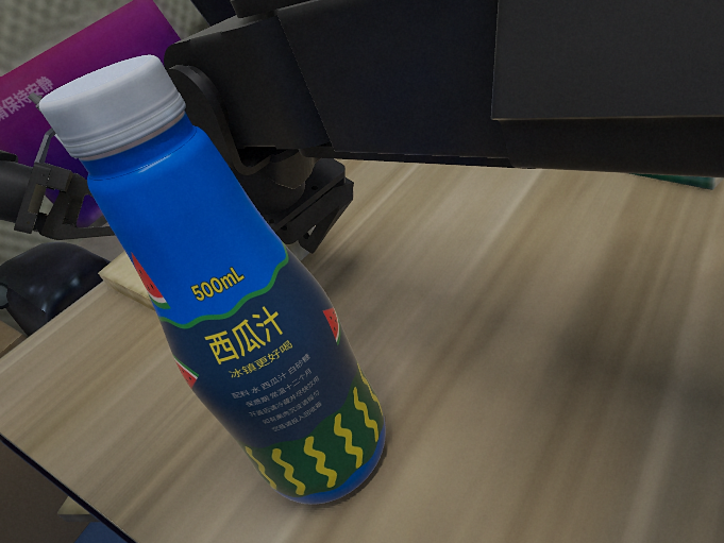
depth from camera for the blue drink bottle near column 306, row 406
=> Approximately 232 millimetres.
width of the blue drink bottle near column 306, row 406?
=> Best guess: 62 millimetres.
